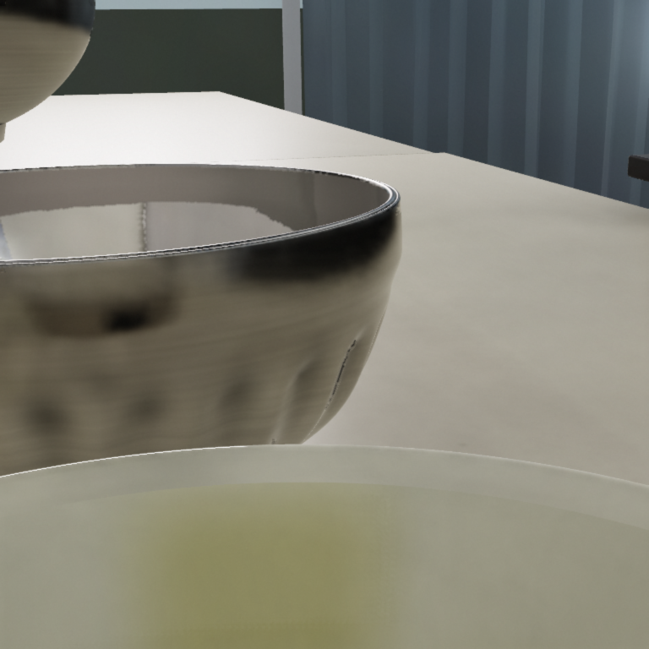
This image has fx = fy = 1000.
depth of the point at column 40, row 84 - 319 mm
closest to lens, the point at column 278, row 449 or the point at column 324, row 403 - the point at column 278, row 449
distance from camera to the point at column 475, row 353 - 337 mm
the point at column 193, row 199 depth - 287 mm
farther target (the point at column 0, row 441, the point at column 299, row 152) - the point at column 299, row 152
